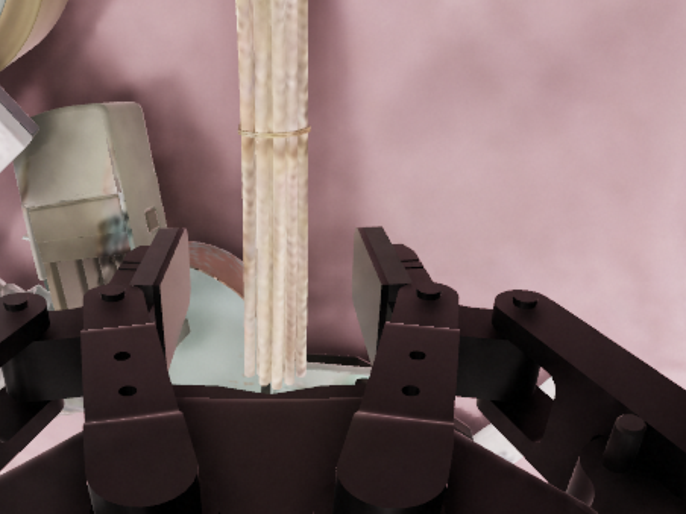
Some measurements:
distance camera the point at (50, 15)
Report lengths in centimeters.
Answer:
19.5 cm.
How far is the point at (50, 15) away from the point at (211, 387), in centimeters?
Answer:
17.8 cm.
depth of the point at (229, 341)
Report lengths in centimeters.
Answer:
31.6 cm.
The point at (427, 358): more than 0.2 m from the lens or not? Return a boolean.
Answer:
False
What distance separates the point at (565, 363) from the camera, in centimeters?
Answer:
9.5 cm.
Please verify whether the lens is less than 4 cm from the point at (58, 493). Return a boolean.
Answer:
False
